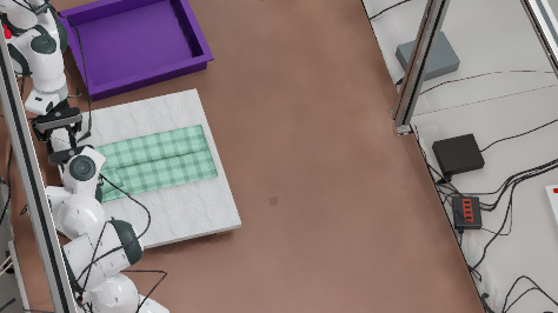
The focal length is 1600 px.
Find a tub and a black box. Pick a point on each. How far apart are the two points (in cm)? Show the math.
Tub: at (160, 27), depth ≈ 479.6 cm
Black box: at (453, 160), depth ≈ 456.1 cm
Difference across the image ≈ 92.0 cm
Depth difference = 479.6 − 456.1 = 23.5 cm
Total distance = √(difference across the image² + depth difference²) = √(92.0² + 23.5²) = 95.0 cm
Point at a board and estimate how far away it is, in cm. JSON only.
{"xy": [173, 211], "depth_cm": 440.2}
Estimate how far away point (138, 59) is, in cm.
473.8
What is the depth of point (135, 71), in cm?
471.8
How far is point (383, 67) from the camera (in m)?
4.744
